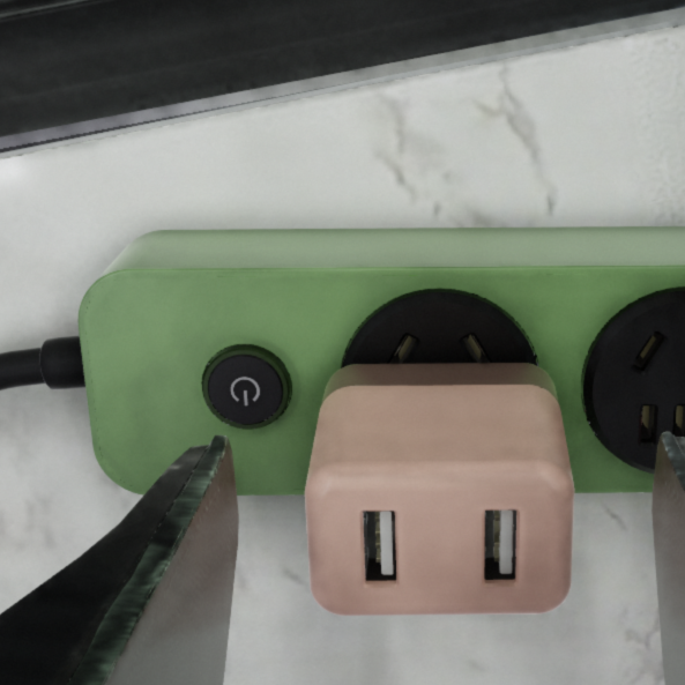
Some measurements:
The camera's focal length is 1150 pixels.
What depth would a depth sensor at the camera report for the pink dual usb charger @ (x=426, y=491) in m? Tell me briefly.
Looks like 0.167 m.
Which of the surface at (x=312, y=492) and the surface at (x=638, y=494) is at the greater distance from the camera? Answer in a sentence.
The farther one is the surface at (x=638, y=494).
As seen in the photo, which lies farther from the camera: the surface at (x=451, y=69) or the surface at (x=593, y=645)? Answer in a sentence.
My answer is the surface at (x=593, y=645).
From where this photo was taken, how far away is the surface at (x=381, y=225) in m? Tell me briefly.
Looks like 0.234 m.
Estimate the real-world distance between the surface at (x=381, y=225) and the pink dual usb charger @ (x=426, y=491). [m] Tell me briefly.
Somewhere around 0.081 m.
what is distance of the surface at (x=531, y=609) to the camera
[m] Tell me briefly.
0.172 m, roughly.
how far away is the surface at (x=602, y=320) from the surface at (x=312, y=492)
[m] Tell me briefly.
Around 0.069 m.
